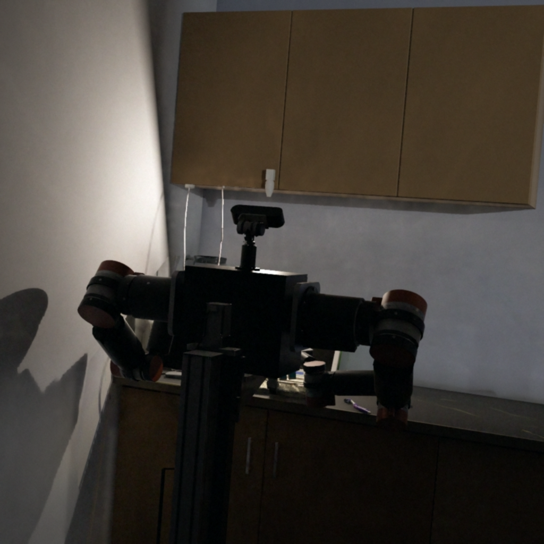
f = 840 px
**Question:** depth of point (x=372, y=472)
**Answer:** Depth: 8.7 ft.

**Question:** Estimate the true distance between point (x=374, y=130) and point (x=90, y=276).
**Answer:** ~3.5 ft

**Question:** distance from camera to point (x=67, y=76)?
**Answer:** 8.3 ft or so.

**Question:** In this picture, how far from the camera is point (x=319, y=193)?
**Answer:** That's 10.0 ft.

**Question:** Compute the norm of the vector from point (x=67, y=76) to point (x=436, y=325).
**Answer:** Around 5.2 ft.

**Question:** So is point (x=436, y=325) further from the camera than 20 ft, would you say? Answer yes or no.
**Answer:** No

